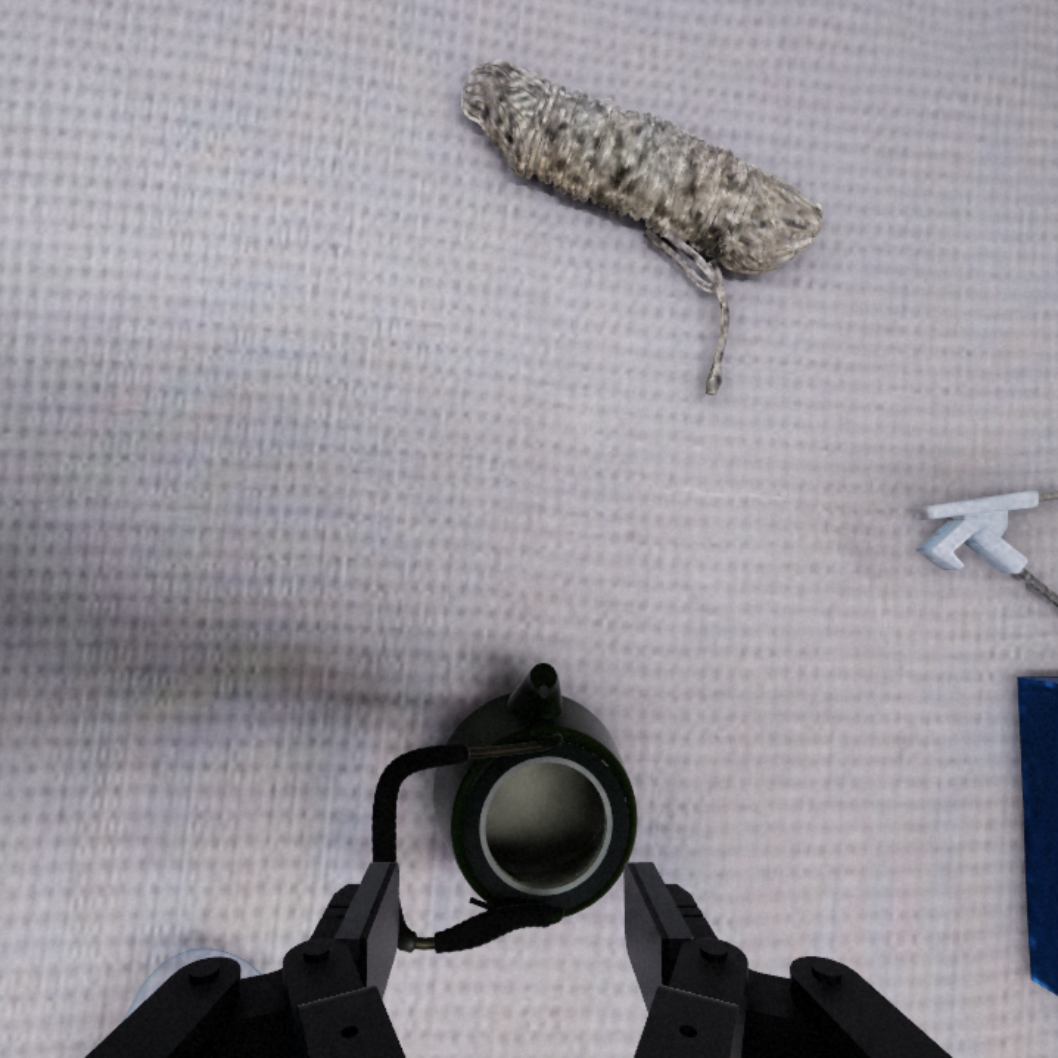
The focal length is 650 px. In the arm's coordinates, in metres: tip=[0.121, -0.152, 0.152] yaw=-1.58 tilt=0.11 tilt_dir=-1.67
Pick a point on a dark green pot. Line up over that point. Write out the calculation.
Dark green pot: at (547, 855)
Going straight down, the gripper lands at: (475, 755)
Error right in the image ≈ 0.040 m
Error up in the image ≈ -0.064 m
Image right, in the arm's axes = (cos(yaw), sin(yaw)) = (cos(-1.58), sin(-1.58)) = (-0.009, -1.000)
Image up, in the arm's axes = (-sin(yaw), cos(yaw)) = (1.000, -0.009)
Move = error right · image right + error up · image up = 0.040 · (-0.009, -1.000) + (-0.064) · (1.000, -0.009) = (-0.064, -0.039) m
Target = tip + move = (0.121, -0.152) + (-0.064, -0.039) = (0.057, -0.191) m
Distance to move = √((-0.064)² + (-0.039)²) = 0.075 m
Lined up before moving (within 0.02 m)? 0.075 ≥ 0.02, so no
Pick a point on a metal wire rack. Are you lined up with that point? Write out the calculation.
Metal wire rack: at (980, 522)
Going straight down, the gripper lands at: (475, 755)
Error right in the image ≈ 0.287 m
Error up in the image ≈ 0.109 m
Image right, in the arm's axes = (cos(yaw), sin(yaw)) = (cos(-1.58), sin(-1.58)) = (-0.009, -1.000)
Image up, in the arm's axes = (-sin(yaw), cos(yaw)) = (1.000, -0.009)
Move = error right · image right + error up · image up = 0.287 · (-0.009, -1.000) + 0.109 · (1.000, -0.009) = (0.106, -0.288) m
Target = tip + move = (0.121, -0.152) + (0.106, -0.288) = (0.227, -0.440) m
Distance to move = √(0.106² + (-0.288)²) = 0.307 m
Lined up (within 0.02 m)? 0.307 ≥ 0.02, so no
